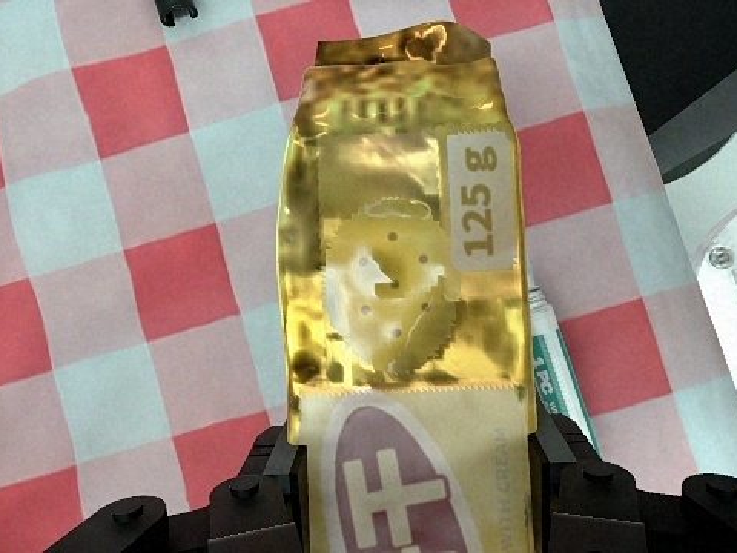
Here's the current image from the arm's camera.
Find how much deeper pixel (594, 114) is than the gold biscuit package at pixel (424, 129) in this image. 13.0cm
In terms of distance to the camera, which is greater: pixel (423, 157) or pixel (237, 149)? pixel (237, 149)
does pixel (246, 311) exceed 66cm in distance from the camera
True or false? false
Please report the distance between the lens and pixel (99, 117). 27.5cm
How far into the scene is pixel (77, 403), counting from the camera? 26.8cm
